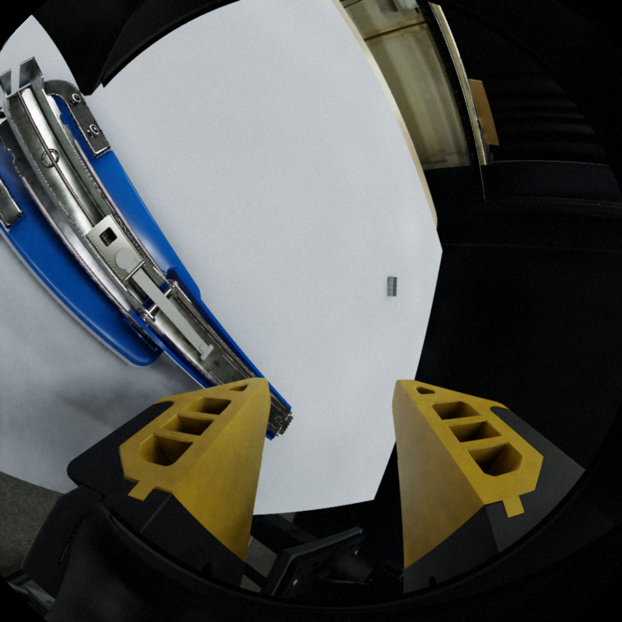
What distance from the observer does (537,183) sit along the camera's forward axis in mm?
944

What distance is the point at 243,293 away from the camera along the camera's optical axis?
16.1 cm

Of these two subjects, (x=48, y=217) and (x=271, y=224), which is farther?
(x=271, y=224)

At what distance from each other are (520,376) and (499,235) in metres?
0.780

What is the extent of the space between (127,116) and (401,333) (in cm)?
37.2

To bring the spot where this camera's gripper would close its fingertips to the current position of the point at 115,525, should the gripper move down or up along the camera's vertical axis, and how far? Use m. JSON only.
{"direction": "up", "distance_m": 0.017}

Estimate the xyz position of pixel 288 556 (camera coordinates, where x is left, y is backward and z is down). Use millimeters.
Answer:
(24, -217, 260)

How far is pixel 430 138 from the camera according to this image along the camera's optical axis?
4.202ft

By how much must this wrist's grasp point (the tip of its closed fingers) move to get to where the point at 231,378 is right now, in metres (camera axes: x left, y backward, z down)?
(0.044, -0.030, 0.003)

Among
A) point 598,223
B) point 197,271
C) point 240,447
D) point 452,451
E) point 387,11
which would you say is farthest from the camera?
point 598,223

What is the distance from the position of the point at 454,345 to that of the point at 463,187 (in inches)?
32.02

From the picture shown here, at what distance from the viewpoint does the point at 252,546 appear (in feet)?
3.387

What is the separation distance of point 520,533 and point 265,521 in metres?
0.426

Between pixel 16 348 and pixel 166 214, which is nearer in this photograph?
pixel 16 348

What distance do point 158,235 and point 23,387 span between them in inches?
3.54

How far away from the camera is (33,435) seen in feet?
0.226

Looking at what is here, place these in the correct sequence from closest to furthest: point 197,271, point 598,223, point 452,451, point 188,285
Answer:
point 452,451 < point 188,285 < point 197,271 < point 598,223

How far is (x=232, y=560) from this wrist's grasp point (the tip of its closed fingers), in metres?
0.065

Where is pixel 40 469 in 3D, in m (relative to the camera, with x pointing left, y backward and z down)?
(0.121, -0.068, 0.071)

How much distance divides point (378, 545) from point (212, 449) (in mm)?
1470

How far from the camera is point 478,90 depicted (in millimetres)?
1003

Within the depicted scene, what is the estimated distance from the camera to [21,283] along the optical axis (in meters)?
0.068

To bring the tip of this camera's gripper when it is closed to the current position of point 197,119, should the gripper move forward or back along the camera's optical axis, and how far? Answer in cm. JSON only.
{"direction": "forward", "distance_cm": 2.4}

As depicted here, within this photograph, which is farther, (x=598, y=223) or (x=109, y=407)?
(x=598, y=223)

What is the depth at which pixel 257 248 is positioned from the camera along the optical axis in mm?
166

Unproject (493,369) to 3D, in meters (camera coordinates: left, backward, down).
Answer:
(-0.817, -1.056, 0.262)

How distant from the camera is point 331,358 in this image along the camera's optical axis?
0.239 meters
